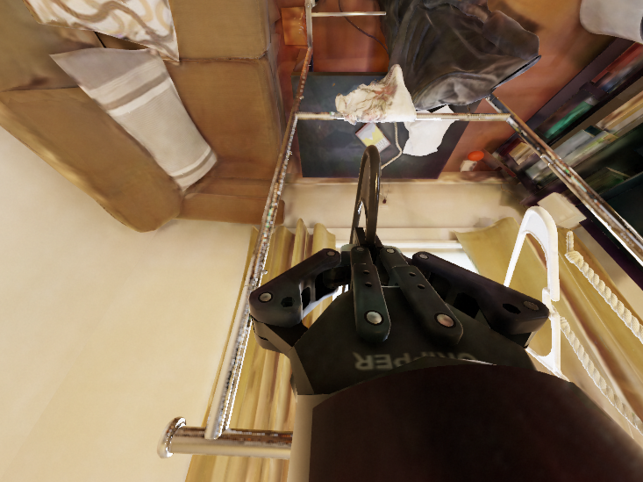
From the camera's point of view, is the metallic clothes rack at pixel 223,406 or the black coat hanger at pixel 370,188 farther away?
The metallic clothes rack
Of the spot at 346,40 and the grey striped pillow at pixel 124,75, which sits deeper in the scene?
The spot at 346,40
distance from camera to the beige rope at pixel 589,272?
Roughly 305 mm
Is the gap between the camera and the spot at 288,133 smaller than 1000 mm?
Yep
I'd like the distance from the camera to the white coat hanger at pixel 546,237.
Roughly 198 mm
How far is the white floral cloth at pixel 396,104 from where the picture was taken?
Roughly 638 mm
